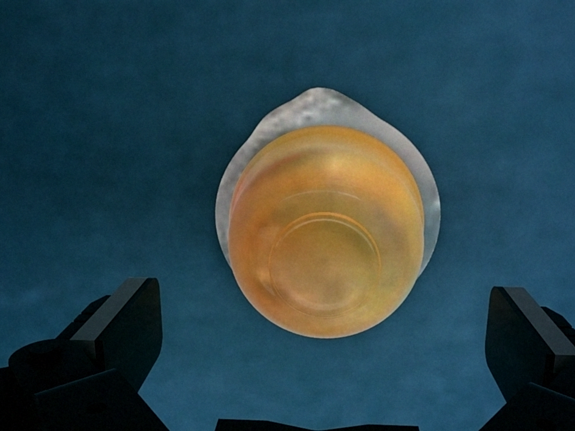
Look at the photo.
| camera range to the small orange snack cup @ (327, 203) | 17 centimeters |
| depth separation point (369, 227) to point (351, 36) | 4 centimeters |
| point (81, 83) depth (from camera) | 22 centimeters |
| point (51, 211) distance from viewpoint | 24 centimeters |
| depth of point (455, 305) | 24 centimeters |
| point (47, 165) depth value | 23 centimeters |
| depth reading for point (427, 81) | 21 centimeters |
